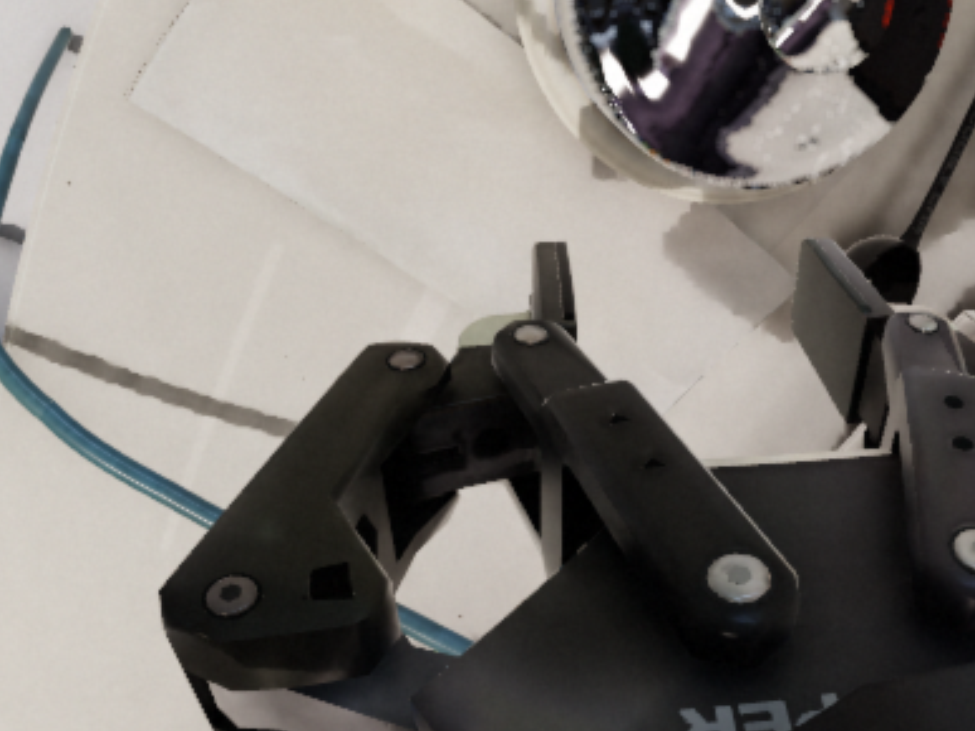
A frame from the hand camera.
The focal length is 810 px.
up-down alignment to the blue cable at (172, 492), tool frame:
down 89 millimetres
forward distance from fingertips along the tool axis to the blue cable at (172, 492):
31 millimetres
closer to TCP (the spot at (736, 323)/the black measuring scoop at (888, 268)):
the spot at (736, 323)
the blue cable at (172, 492) lateral position vs fingertips:
left 143 millimetres
